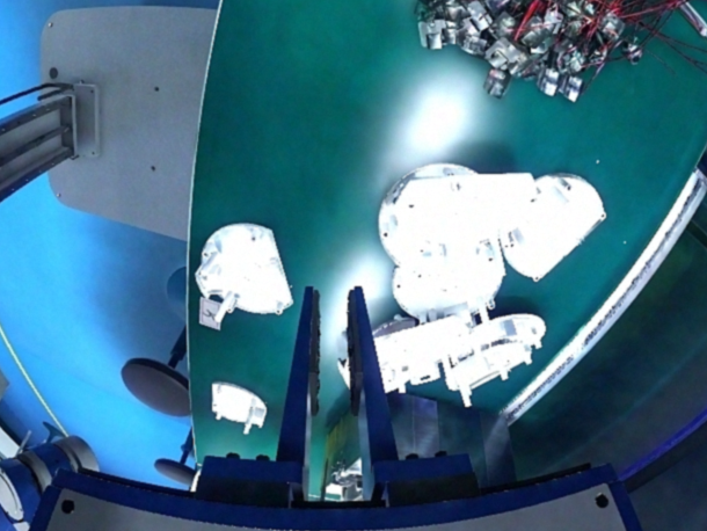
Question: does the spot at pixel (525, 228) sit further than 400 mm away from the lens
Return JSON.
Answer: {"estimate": false}

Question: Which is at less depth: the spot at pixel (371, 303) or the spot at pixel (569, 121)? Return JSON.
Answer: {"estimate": "spot at pixel (569, 121)"}

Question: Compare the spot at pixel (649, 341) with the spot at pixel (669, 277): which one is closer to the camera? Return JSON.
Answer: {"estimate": "spot at pixel (669, 277)"}

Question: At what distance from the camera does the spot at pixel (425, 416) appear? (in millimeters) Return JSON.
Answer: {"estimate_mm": 327}

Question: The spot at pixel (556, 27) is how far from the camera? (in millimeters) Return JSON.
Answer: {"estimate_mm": 150}

